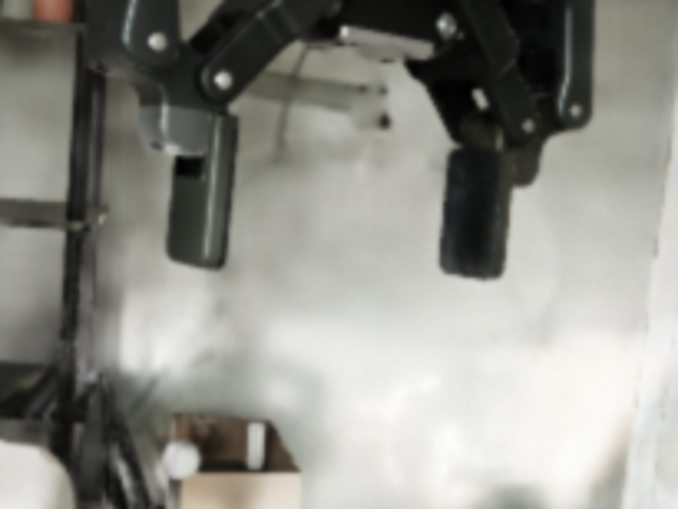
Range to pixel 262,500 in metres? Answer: 1.79
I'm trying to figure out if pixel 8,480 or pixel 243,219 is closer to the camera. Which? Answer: pixel 8,480
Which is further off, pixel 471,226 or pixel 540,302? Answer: pixel 540,302
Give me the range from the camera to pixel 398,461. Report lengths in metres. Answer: 2.16
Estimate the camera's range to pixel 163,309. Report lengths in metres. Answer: 2.00
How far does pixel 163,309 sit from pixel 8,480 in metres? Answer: 1.62
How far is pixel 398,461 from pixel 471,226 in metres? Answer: 1.94
